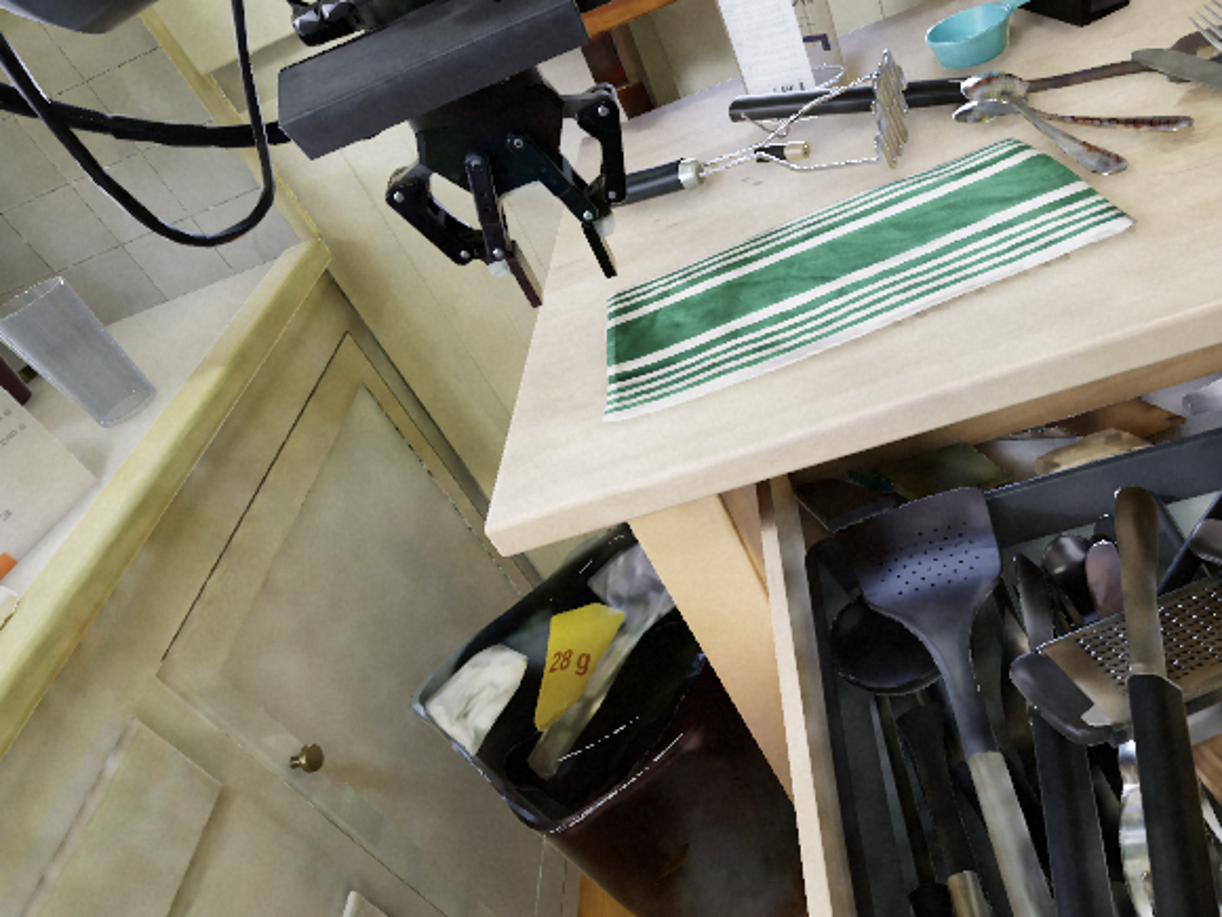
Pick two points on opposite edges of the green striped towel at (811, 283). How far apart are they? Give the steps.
Real size ≈ 32.2 cm
Edge pixels: (607, 364), (1080, 177)
Apparent size = sqrt((1080 - 607)^2 + (364 - 177)^2) = 509 px
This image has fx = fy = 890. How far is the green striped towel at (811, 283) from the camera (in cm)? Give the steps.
Distance from the camera = focal length * real size / apparent size = 890 * 32.2 / 509 = 56.3 cm
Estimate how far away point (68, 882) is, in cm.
62.6
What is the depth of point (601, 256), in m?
0.530
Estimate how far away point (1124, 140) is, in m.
0.583
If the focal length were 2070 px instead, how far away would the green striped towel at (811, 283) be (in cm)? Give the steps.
Distance from the camera = focal length * real size / apparent size = 2070 * 32.2 / 509 = 131.0 cm
